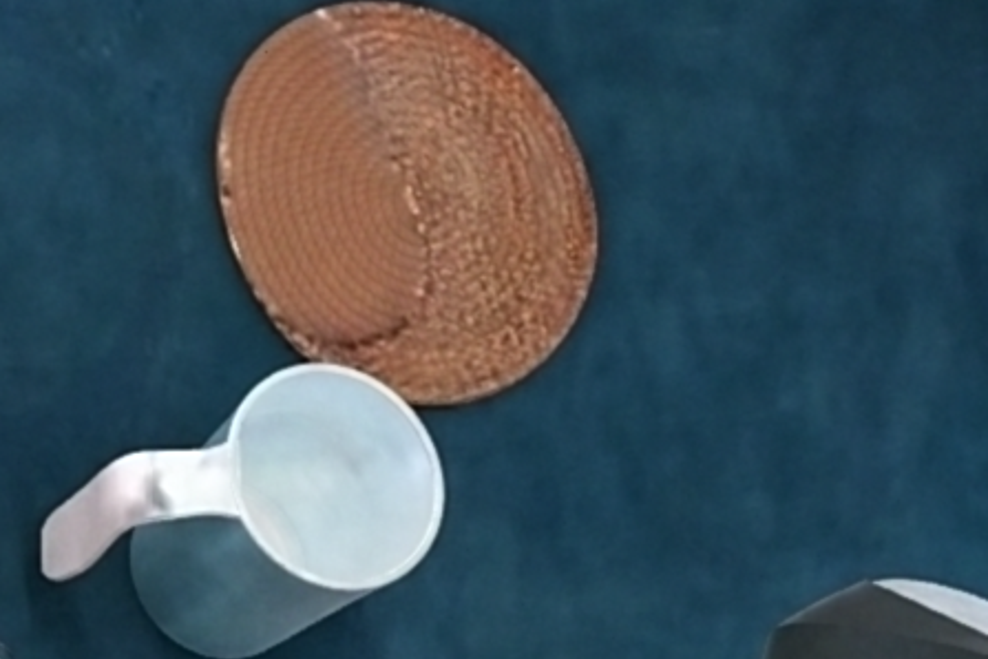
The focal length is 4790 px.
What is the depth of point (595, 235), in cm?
174.3
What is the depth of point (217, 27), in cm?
171.0
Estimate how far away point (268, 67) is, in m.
1.707
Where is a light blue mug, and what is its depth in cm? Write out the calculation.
Location: (292, 509)
Opposite edges: (135, 585), (424, 428)
Apparent size = √((424 - 135)² + (585 - 428)²) = 329 px
Real size ≈ 11.6 cm
Distance = focal length · real size / apparent size = 4790 · 11.6 / 329 = 168.9 cm
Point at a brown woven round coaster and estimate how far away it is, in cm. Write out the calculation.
Location: (405, 197)
Opposite edges: (312, 13), (501, 391)
Apparent size = √((501 - 312)² + (391 - 13)²) = 423 px
Real size ≈ 15.3 cm
Distance = focal length · real size / apparent size = 4790 · 15.3 / 423 = 173.3 cm
